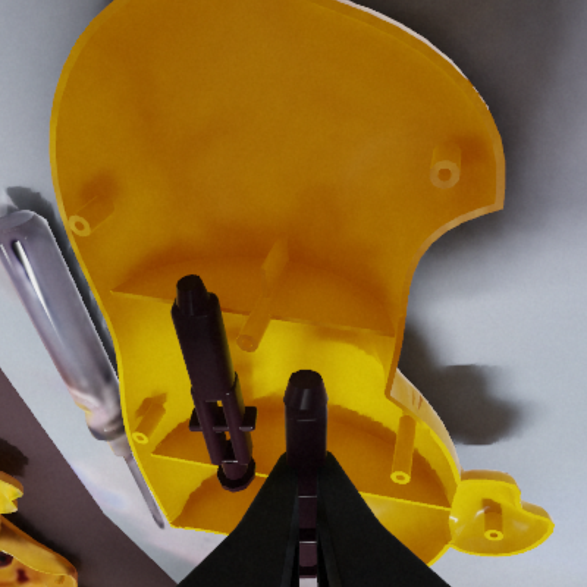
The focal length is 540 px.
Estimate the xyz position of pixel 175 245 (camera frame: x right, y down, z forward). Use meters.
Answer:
(-0.026, -0.010, 0.121)

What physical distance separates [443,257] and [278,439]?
69 mm

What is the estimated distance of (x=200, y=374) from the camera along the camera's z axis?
0.370ft

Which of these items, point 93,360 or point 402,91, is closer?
point 402,91

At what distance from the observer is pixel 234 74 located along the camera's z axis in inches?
3.78

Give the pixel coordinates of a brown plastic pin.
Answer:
(210,341)

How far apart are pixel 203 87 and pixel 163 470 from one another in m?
0.10

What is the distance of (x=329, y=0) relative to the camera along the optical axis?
0.07 metres

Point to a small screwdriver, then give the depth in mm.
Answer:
[37,247], 134 mm

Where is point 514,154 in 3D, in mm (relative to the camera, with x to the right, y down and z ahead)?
(40, -25, 99)

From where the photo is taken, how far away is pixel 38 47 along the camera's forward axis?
0.12 metres

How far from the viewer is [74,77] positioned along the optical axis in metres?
0.09

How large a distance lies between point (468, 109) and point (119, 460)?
0.18 meters

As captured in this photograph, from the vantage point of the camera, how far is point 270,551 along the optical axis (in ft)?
0.22

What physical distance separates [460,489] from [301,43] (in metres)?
0.10

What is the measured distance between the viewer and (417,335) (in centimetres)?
12.9

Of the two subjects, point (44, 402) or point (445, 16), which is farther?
point (44, 402)

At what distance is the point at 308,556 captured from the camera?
0.12 metres

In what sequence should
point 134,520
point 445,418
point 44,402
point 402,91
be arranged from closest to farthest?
1. point 402,91
2. point 445,418
3. point 44,402
4. point 134,520
